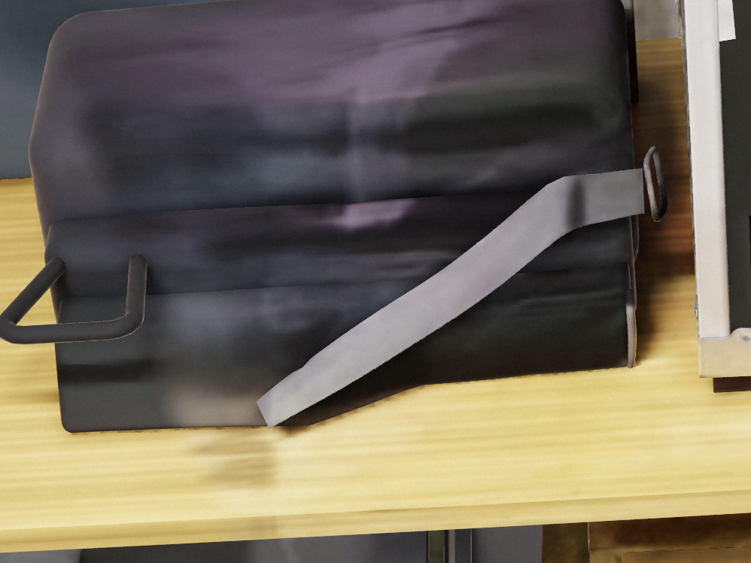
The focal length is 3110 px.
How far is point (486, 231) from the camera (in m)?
2.326
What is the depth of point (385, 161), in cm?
234.2
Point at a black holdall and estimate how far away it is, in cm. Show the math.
Pixel: (207, 230)
Edges: (41, 227), (643, 188)
Size in the image = √((643 - 41)² + (227 - 188)²) = 603 px
Physical size ≈ 46.4 cm
Depth = focal length · physical size / size in the image = 3110 · 46.4 / 603 = 239.3 cm
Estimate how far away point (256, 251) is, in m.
2.346
